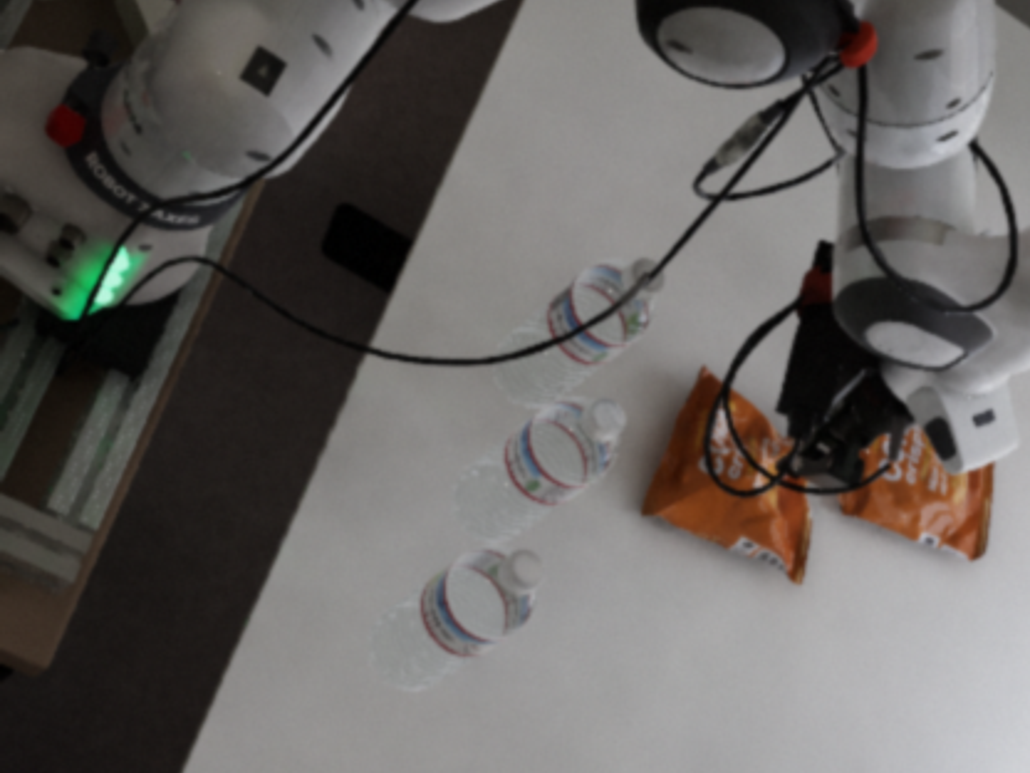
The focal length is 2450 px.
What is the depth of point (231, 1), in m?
1.423
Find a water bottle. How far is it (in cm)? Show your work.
Pixel: (407, 635)
Edges: (425, 582), (475, 657)
Apparent size = sqrt((475 - 425)^2 + (657 - 582)^2) = 90 px
Real size: about 6.2 cm
Depth = focal length * real size / apparent size = 2450 * 6.2 / 90 = 168.8 cm
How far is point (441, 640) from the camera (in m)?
1.665
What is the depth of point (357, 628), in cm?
175.6
